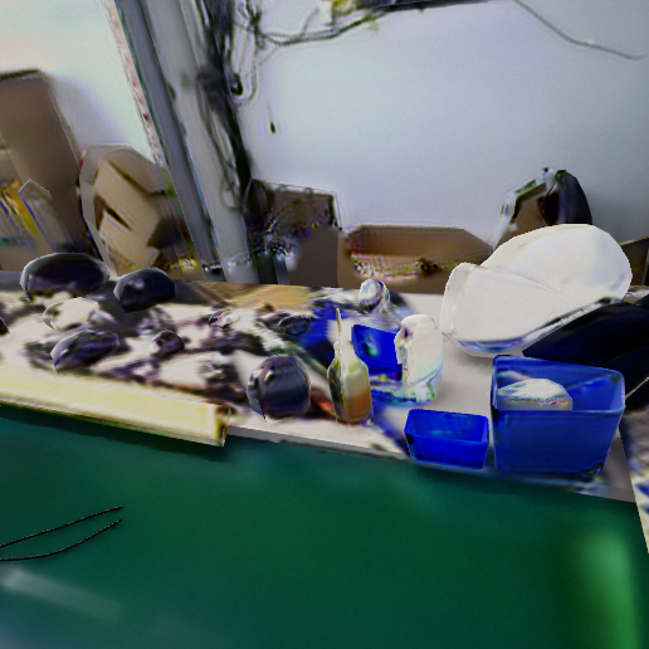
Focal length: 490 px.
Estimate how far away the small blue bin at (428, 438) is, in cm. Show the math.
True size ~ 10.2 cm
Opposite edges: (405, 434), (489, 443)
Size in the image = sqrt((489 - 405)**2 + (443 - 434)**2) = 84 px
Depth = focal length * true size / size in the image = 490 * 10.2 / 84 = 59.5 cm
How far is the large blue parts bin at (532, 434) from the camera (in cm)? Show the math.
True size ~ 13.8 cm
Opposite edges: (490, 412), (619, 422)
Size in the image = sqrt((619 - 490)**2 + (422 - 412)**2) = 129 px
Depth = focal length * true size / size in the image = 490 * 13.8 / 129 = 52.4 cm
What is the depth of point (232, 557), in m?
0.55
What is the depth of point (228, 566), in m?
0.55
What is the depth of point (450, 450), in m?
0.59
